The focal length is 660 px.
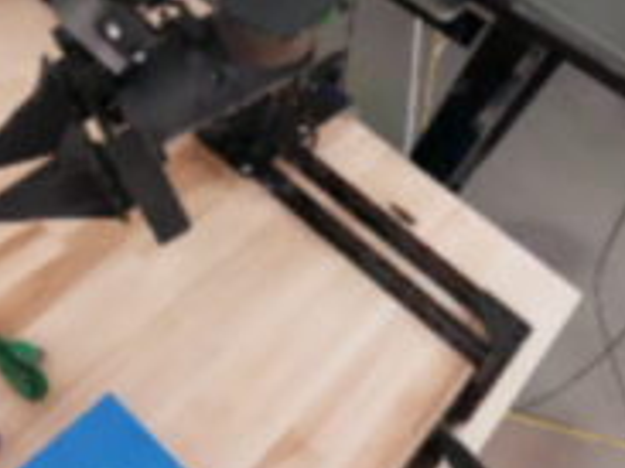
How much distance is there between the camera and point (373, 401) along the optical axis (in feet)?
2.074

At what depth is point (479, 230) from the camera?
0.817 m

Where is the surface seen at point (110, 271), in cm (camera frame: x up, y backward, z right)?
(-3.6, -61.4, -19.9)

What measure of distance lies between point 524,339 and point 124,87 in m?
0.511

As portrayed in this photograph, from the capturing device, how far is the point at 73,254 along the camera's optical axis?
2.004 feet

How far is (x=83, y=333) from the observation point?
56.9cm

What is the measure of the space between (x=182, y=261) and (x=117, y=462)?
0.784 ft

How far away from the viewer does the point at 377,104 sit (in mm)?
2246

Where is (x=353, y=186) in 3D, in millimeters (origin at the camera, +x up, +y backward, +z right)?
(54, -763, 38)

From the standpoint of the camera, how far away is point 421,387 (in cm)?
66.0

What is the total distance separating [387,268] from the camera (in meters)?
0.713

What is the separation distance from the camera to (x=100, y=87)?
0.351 meters

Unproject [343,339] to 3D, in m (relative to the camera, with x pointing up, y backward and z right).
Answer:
(-0.104, -0.661, 0.023)

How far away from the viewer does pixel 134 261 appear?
2.068 ft

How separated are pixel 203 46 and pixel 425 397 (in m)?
0.425
